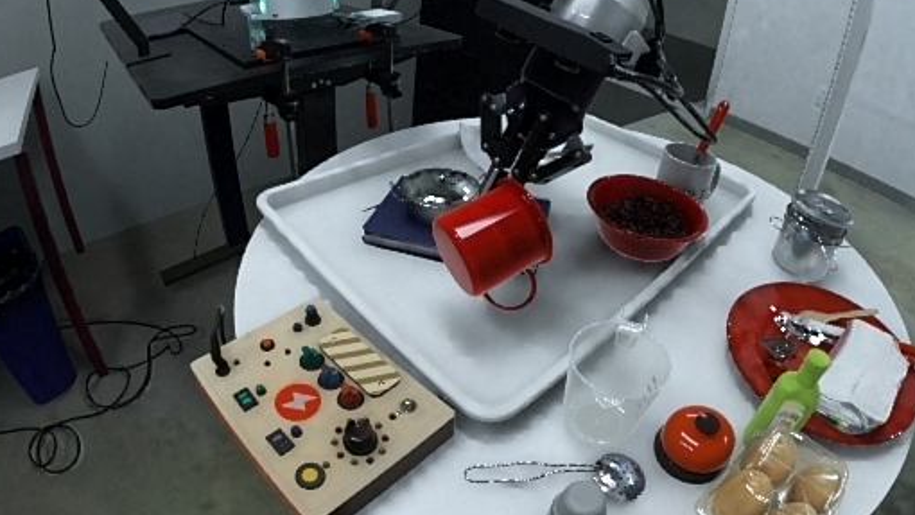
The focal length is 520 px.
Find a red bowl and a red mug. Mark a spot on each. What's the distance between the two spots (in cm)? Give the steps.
Red bowl: at (607, 187), depth ≈ 70.0 cm
Red mug: at (483, 223), depth ≈ 43.9 cm
Difference in the image plane ≈ 15.3 cm
Depth difference = 70.0 − 43.9 = 26.1 cm
Straight-line distance = √(difference in the image plane² + depth difference²) = √(15.3² + 26.1²) = 30.3 cm
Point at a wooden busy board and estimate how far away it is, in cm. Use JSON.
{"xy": [313, 415], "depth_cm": 36.1}
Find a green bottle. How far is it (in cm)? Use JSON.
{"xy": [797, 393], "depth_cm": 35.9}
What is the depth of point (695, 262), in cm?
66.1
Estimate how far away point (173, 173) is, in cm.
174.4
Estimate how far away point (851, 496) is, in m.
0.355
